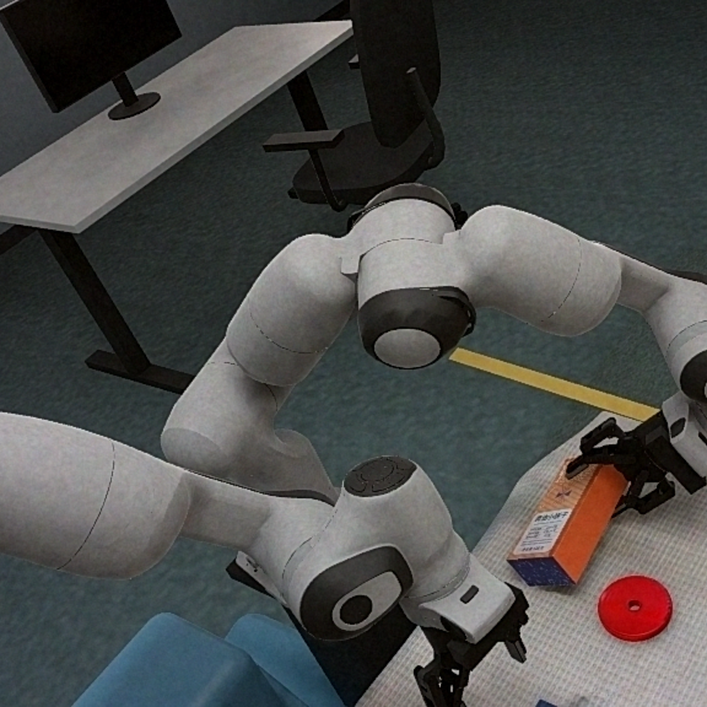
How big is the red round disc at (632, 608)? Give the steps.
Physical size ≈ 9.4 cm
Opposite edges: (597, 608), (672, 608)
Size in the image = 672 − 597 = 75 px
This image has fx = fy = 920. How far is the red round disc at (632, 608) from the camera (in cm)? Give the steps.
Distance = focal length × physical size ÷ size in the image = 920 × 9.4 ÷ 75 = 115.3 cm
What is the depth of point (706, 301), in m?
1.133
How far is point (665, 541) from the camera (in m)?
1.257
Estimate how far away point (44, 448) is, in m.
0.691
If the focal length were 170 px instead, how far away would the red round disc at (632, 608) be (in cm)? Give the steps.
Distance = focal length × physical size ÷ size in the image = 170 × 9.4 ÷ 75 = 21.3 cm
